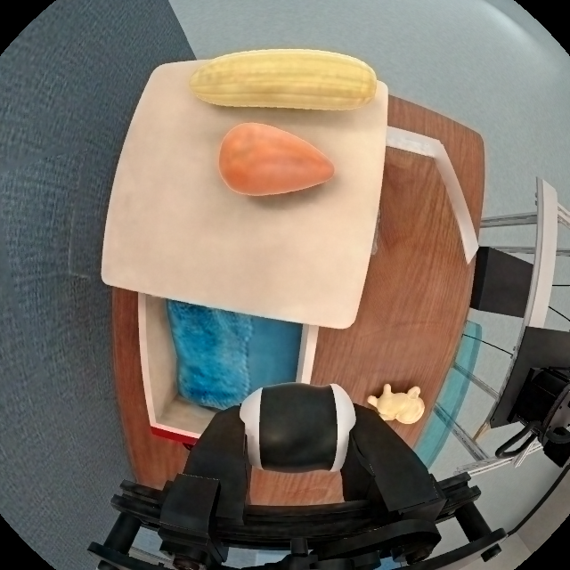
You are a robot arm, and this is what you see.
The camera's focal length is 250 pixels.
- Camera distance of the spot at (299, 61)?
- 0.078 metres.
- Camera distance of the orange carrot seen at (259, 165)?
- 0.087 metres.
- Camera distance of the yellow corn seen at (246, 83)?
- 0.086 metres.
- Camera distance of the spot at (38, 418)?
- 0.116 metres.
